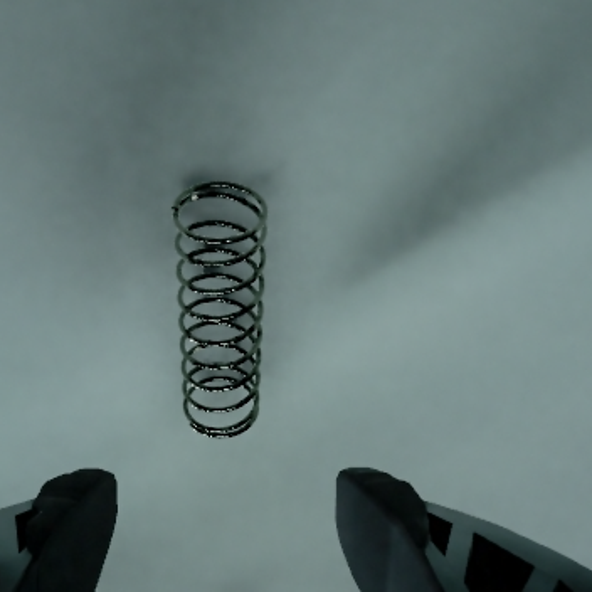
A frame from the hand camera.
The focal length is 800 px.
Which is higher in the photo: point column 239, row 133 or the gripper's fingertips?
Point column 239, row 133.

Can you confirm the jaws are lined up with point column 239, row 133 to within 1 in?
No.

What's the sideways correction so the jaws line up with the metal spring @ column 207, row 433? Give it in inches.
0.2 in to the left.

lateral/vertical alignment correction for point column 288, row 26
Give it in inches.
0.3 in to the right / 2.8 in up.

